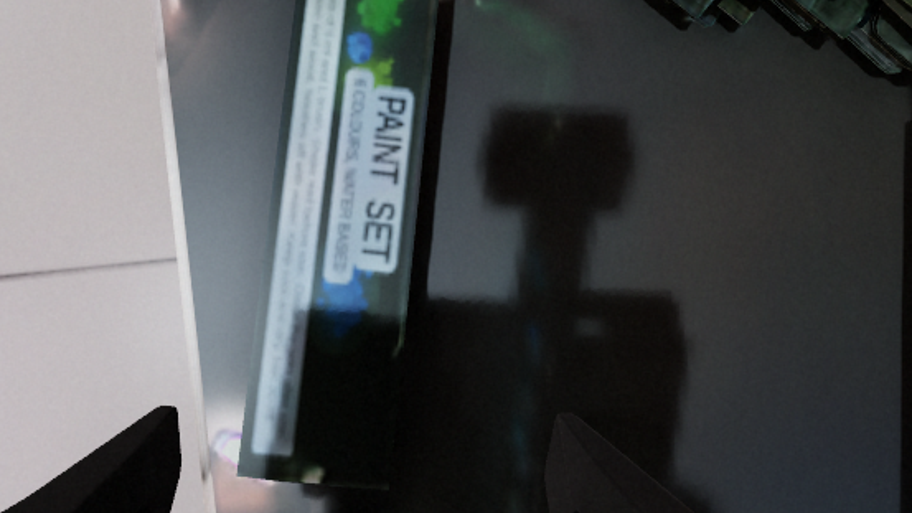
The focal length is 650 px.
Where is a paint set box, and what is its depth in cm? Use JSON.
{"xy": [324, 421], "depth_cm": 18.1}
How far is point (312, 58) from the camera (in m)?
0.191
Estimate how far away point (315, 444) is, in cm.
18.0
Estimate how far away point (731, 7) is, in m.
0.220
